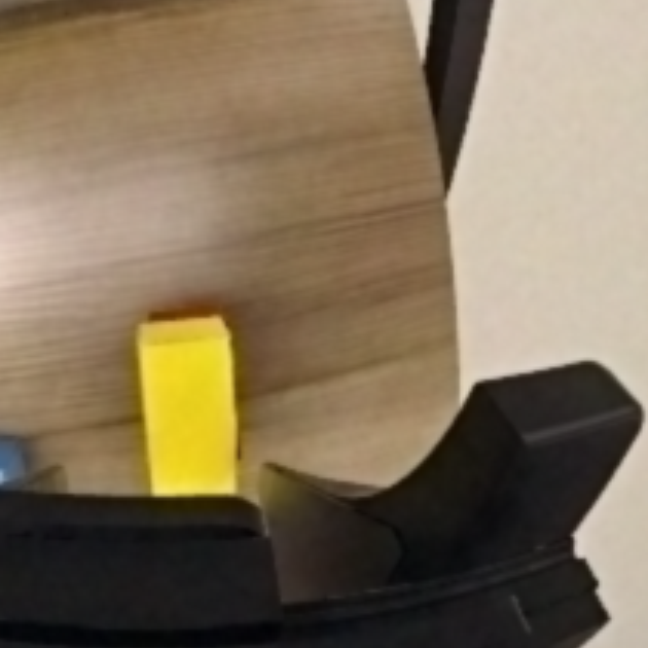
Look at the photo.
- What's farther from the viewpoint: the yellow block near (202, 371) or the point at (273, 248)?
= point at (273, 248)
- farther from camera: the point at (69, 1) or the point at (91, 393)?
= point at (91, 393)
- Tell me which of the point at (106, 35) and the point at (359, 334) sits nearer to the lens.
= point at (106, 35)
- Where along the depth axis is the point at (202, 60), counting from the camera? (Unit: mm) Number only.
= 209
- How far from the camera would you say the point at (260, 208) is? (Unit: mm) Number only.
= 231
- Give the 3D distance separating the point at (273, 248) and the yellow block near (202, 371). (Unit: mm) Number only.
= 76
